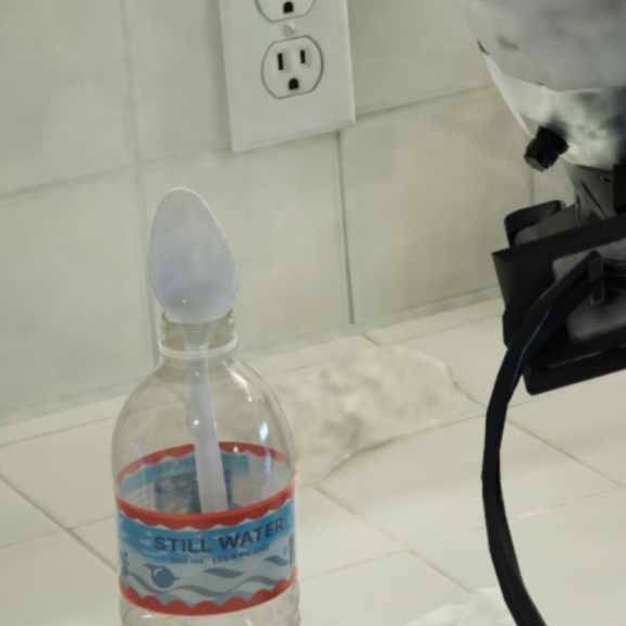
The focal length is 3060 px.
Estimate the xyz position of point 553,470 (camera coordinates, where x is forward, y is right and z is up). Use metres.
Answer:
(1.375, 0.108, -0.071)

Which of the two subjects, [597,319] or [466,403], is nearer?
[597,319]

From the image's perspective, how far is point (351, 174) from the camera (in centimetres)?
153.6

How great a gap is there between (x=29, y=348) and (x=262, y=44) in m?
0.186

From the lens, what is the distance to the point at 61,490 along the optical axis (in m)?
1.395

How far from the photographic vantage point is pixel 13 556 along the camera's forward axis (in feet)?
4.360

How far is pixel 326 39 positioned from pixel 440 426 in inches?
8.08

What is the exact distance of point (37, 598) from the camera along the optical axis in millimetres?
1287

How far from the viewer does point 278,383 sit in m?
1.437

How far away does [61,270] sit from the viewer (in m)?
1.473

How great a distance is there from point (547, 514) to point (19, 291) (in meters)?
0.294

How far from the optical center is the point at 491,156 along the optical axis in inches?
61.94

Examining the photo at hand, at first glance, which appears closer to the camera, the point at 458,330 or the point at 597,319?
the point at 597,319

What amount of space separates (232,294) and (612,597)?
0.293 metres

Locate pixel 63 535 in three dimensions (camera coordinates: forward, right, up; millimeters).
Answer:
(1347, -110, -98)

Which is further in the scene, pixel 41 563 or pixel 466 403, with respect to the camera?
pixel 466 403

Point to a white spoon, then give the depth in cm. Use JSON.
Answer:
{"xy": [199, 247], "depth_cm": 102.7}

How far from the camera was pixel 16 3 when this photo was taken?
4.673ft
